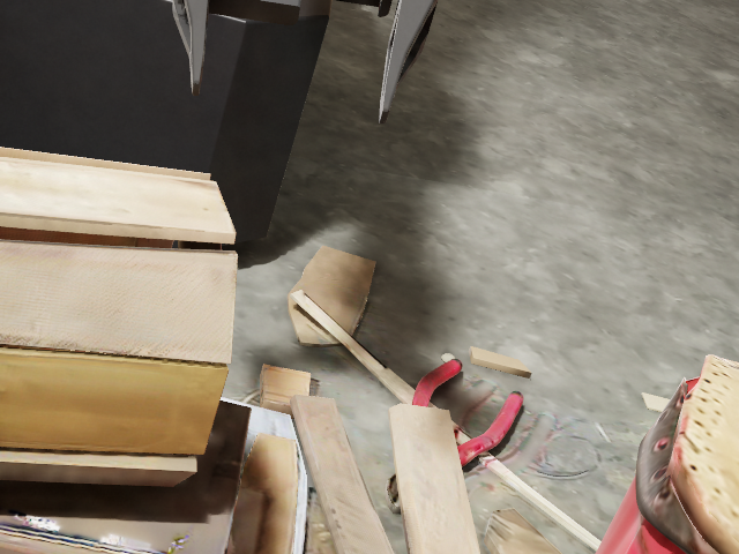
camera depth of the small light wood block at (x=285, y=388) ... 108.5 cm
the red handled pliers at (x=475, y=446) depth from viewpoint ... 108.2 cm
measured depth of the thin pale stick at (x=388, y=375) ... 115.0 cm
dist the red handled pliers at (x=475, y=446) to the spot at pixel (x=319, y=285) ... 23.9 cm
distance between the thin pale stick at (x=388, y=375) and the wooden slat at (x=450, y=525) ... 19.0 cm
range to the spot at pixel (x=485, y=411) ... 116.1 cm
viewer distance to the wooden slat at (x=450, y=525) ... 99.0 cm
